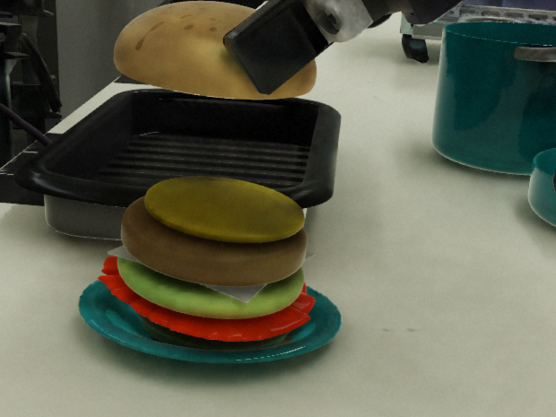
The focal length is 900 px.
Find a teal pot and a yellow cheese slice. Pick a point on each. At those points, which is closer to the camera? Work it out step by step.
Teal pot: pixel (495, 124), depth ≈ 55.7 cm
Yellow cheese slice: pixel (231, 206), depth ≈ 32.1 cm
Compare the depths: 32.1 < 55.7
Answer: yellow cheese slice
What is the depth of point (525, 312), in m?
0.38
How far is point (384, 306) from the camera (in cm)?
37.8
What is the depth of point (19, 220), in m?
0.45
